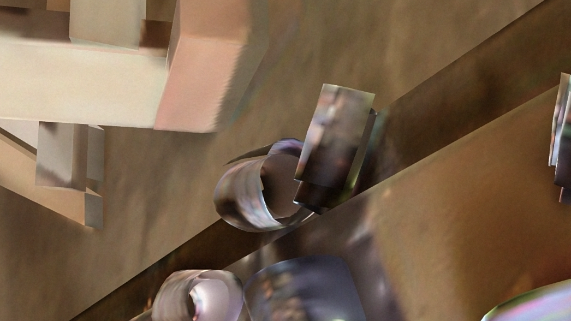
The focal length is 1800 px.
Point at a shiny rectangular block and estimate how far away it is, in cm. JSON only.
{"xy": [334, 120], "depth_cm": 43.1}
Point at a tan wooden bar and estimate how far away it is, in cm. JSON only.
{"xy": [87, 206], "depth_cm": 209.0}
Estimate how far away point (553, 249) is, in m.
0.357
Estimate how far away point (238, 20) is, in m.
1.694
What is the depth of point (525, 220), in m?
0.366
